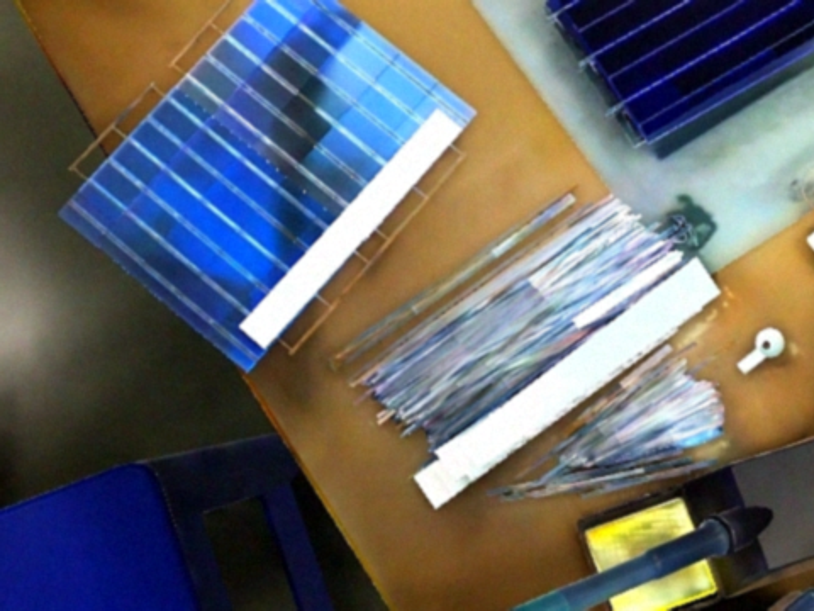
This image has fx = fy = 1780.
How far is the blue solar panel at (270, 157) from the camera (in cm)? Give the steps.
Real span ≈ 21.8 cm
Endpoints: (154, 294), (378, 32)
Span in the image = sqrt((378 - 154)^2 + (294 - 32)^2) = 345 px
Depth = focal length * real span / span in the image = 1780 * 21.8 / 345 = 112.5 cm
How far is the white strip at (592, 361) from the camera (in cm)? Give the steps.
Real span ≈ 18.2 cm
Endpoints: (469, 454), (708, 274)
Span in the image = sqrt((708 - 469)^2 + (454 - 274)^2) = 299 px
Depth = focal length * real span / span in the image = 1780 * 18.2 / 299 = 108.3 cm
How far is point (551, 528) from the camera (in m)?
1.065
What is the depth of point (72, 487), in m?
1.368
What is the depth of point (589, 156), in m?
1.117
